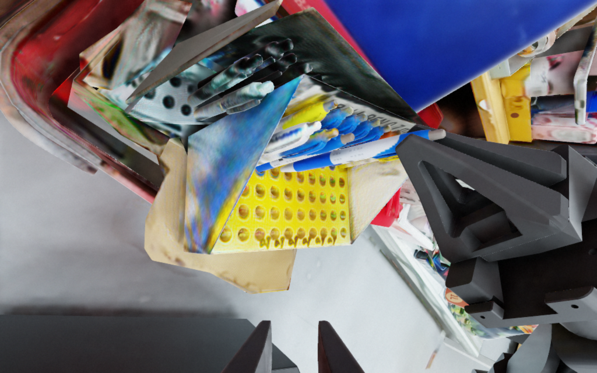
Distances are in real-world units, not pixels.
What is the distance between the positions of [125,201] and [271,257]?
1.388 feet

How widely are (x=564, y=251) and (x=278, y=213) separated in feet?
0.619

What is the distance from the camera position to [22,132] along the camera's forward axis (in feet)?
0.997

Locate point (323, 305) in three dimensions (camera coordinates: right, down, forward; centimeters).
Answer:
(8.4, 40.4, 100.3)

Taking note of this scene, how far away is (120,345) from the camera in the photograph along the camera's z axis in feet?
1.588

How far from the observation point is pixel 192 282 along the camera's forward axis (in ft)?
2.296

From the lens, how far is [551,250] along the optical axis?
0.157 meters

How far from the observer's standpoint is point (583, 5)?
21.6 centimetres

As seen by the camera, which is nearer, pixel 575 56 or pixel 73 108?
pixel 73 108

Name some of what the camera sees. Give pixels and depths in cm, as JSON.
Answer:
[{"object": "white pen", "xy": [302, 133], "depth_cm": 16.9}, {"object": "blue pen", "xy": [383, 147], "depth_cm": 18.1}]

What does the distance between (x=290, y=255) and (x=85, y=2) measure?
376 mm

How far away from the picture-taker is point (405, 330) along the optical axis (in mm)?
1389

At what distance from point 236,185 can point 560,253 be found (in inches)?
7.16

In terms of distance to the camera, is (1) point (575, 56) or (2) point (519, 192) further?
(1) point (575, 56)

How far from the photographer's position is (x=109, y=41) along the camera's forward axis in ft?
0.701

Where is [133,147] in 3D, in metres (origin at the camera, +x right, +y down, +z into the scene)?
(-0.206, -0.048, 0.370)

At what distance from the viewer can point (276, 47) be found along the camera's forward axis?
16.8 centimetres

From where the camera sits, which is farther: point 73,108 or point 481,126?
point 481,126
